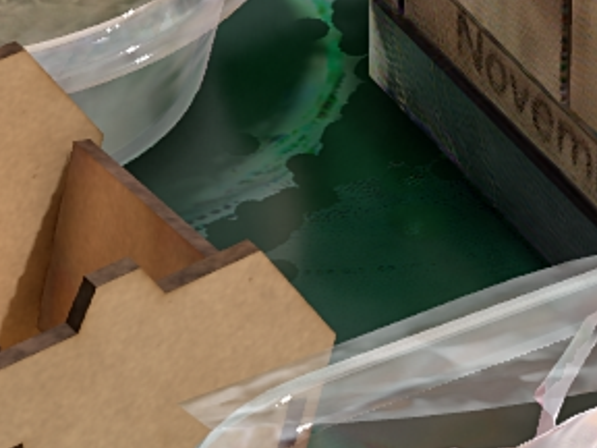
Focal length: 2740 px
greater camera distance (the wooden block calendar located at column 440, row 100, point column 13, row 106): The wooden block calendar located at column 440, row 100.
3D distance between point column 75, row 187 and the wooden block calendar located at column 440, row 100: 3.0 in.
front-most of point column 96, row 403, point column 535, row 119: Point column 96, row 403.
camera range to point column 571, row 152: 16.2 in.
